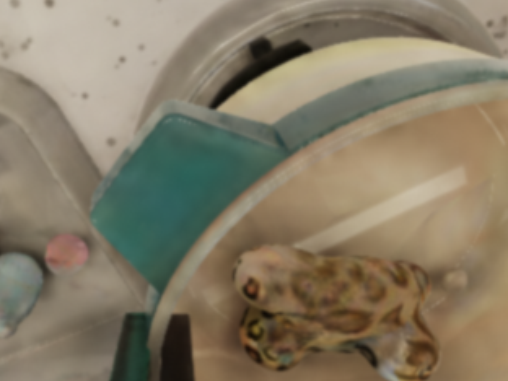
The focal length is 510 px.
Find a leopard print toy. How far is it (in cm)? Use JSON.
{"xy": [385, 306], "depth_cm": 14.3}
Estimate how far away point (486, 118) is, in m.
0.14
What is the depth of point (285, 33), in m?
0.15
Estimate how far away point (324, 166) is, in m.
0.15
